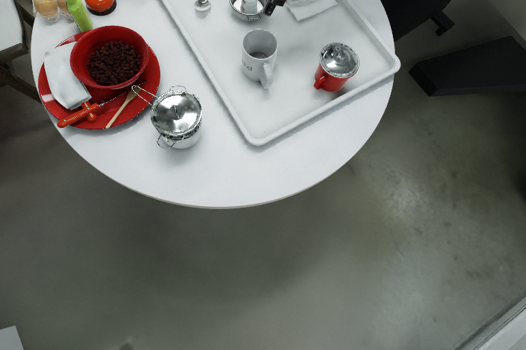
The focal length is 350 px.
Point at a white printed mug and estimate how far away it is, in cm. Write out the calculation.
Location: (253, 41)
Endpoints: (254, 80), (262, 29)
Size in the image = √((262 - 254)² + (80 - 29)²) = 52 px
Real size ≈ 11.9 cm
Distance = focal length · real size / size in the image = 350 · 11.9 / 52 = 80.1 cm
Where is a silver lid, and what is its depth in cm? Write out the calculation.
Location: (331, 55)
Endpoints: (319, 60), (359, 60)
Size in the image = 359 - 319 = 40 px
Real size ≈ 9.4 cm
Distance = focal length · real size / size in the image = 350 · 9.4 / 40 = 82.2 cm
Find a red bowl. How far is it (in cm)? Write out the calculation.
Location: (128, 37)
Endpoints: (70, 57), (148, 57)
Size in the image = 148 - 70 = 78 px
Real size ≈ 16.3 cm
Distance = focal length · real size / size in the image = 350 · 16.3 / 78 = 73.1 cm
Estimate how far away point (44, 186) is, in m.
1.40
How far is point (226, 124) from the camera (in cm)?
80.1
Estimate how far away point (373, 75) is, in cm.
89.3
